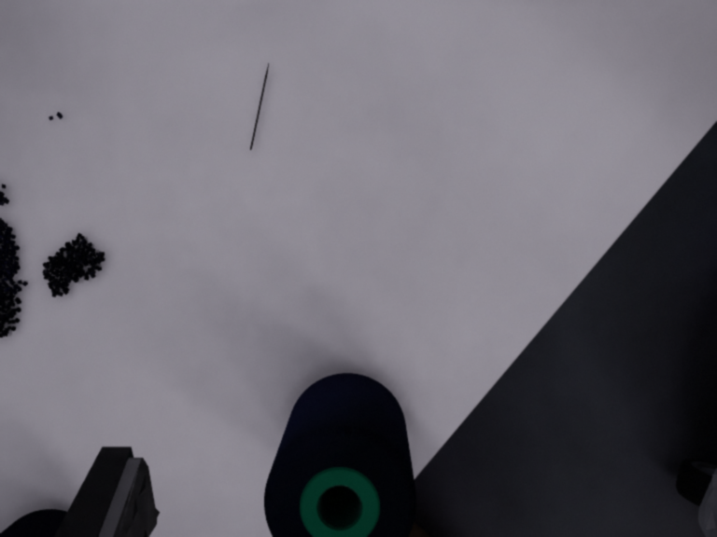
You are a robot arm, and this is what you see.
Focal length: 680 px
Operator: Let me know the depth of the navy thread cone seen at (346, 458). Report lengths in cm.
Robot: Around 24.9 centimeters
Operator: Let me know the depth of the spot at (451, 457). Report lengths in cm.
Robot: Around 106.8 centimeters
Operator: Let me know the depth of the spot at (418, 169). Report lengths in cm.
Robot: Around 36.4 centimeters
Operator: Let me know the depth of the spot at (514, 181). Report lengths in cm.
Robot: Around 36.3 centimeters
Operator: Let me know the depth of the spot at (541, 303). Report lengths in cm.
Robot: Around 36.4 centimeters
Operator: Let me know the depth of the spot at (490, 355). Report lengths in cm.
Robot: Around 36.5 centimeters
